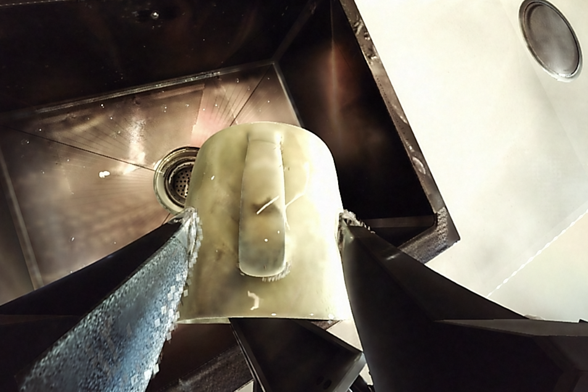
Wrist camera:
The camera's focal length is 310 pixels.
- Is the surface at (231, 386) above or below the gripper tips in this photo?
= Below.
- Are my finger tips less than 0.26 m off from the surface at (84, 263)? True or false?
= False.
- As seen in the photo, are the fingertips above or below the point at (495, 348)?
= Above.
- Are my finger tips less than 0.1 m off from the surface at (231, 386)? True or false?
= False.
